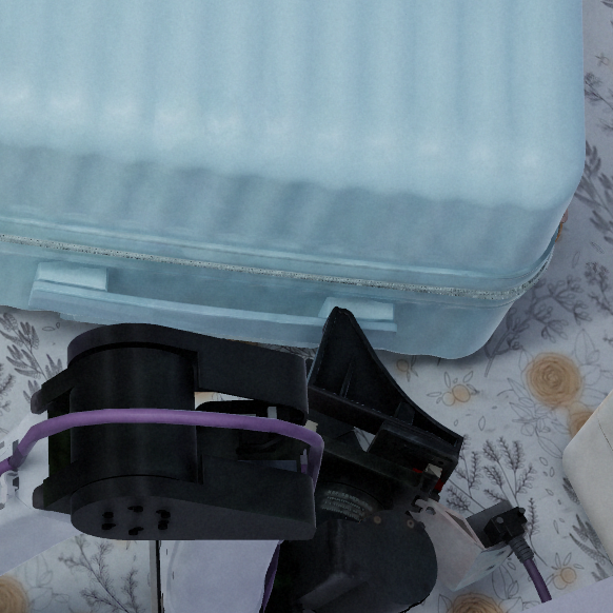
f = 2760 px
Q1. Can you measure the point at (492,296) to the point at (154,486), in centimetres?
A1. Approximately 45 centimeters

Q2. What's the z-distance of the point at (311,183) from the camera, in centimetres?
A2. Approximately 160 centimeters

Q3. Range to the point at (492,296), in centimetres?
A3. Approximately 171 centimeters

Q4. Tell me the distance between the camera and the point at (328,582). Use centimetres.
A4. Approximately 153 centimeters

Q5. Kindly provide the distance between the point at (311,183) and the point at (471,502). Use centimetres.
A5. Approximately 29 centimeters

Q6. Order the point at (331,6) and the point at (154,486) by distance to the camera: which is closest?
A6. The point at (154,486)

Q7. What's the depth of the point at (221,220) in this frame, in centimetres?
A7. Approximately 163 centimeters

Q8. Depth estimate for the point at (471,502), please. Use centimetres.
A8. Approximately 179 centimeters

